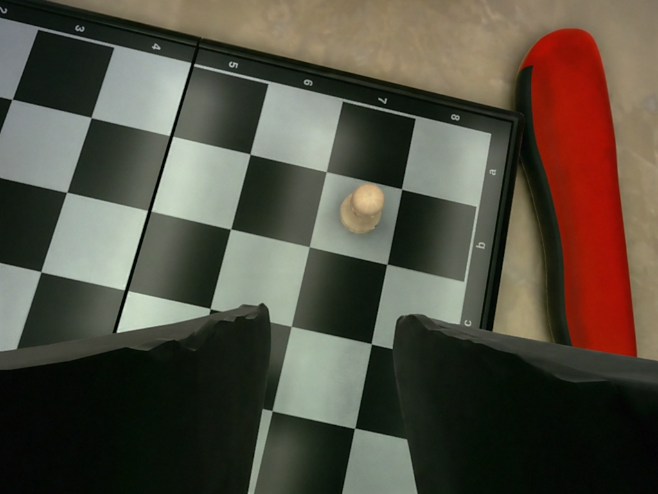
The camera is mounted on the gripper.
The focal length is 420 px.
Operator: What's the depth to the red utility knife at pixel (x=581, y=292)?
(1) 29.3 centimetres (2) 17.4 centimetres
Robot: 2
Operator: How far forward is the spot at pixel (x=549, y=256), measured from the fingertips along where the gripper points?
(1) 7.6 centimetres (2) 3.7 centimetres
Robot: 1
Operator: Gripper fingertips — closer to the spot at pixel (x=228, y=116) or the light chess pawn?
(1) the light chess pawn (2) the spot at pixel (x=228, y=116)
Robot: 1
